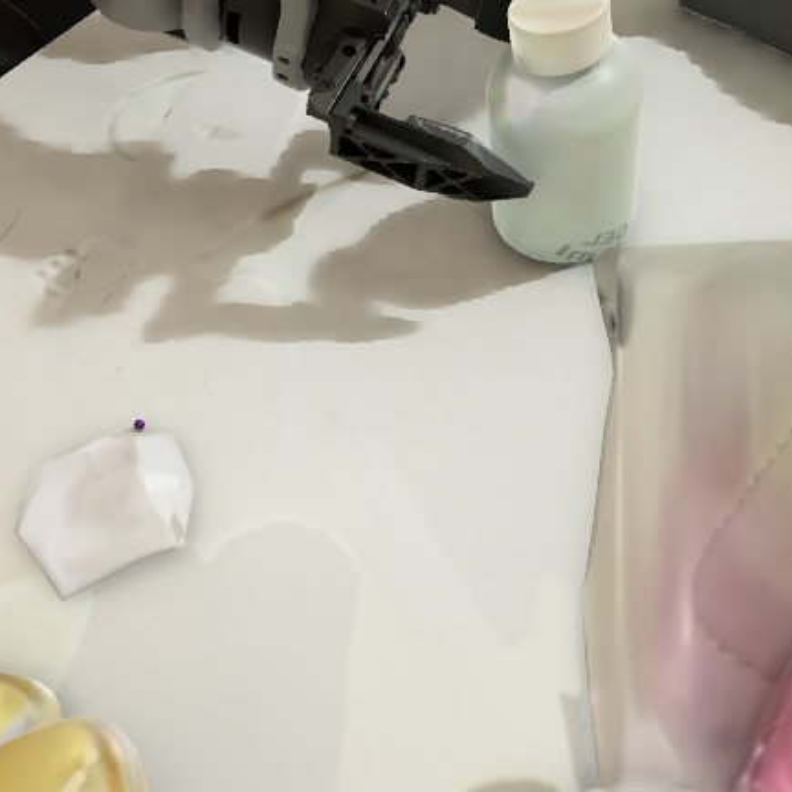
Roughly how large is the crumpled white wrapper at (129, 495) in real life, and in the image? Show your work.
True size ≈ 6.9 cm
Endpoints: (24, 544), (187, 469)
Size in the image = √((187 - 24)² + (544 - 469)²) = 179 px
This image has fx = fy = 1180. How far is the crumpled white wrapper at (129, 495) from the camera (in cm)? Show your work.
Distance from the camera = focal length × true size / size in the image = 1180 × 6.9 / 179 = 45.5 cm
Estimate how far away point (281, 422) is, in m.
0.481
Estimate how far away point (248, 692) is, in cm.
41.7
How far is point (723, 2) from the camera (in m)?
0.561
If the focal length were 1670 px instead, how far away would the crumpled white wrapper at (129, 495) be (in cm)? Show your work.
Distance from the camera = focal length × true size / size in the image = 1670 × 6.9 / 179 = 64.4 cm
